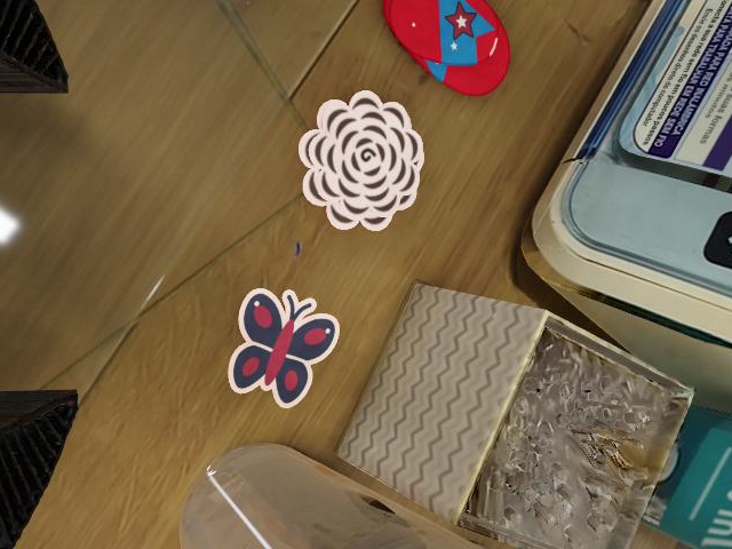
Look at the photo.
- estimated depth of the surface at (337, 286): 13.5in
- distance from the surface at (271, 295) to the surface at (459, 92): 4.8in
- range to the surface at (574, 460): 11.8in
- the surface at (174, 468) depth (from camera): 12.5in
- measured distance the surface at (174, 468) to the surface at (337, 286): 3.9in
